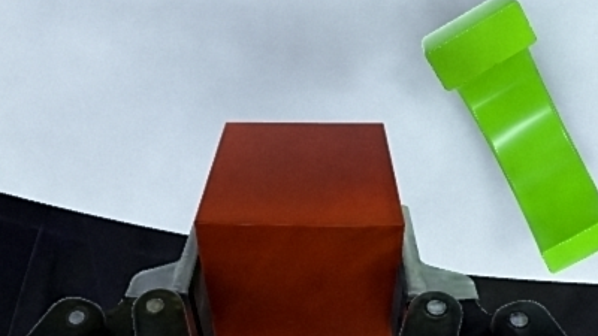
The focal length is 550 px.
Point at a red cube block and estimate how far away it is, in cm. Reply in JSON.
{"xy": [296, 224], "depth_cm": 12.6}
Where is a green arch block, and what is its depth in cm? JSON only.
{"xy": [468, 57], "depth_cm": 19.9}
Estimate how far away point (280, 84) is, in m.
0.288
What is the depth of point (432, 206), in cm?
32.1
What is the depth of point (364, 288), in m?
0.135
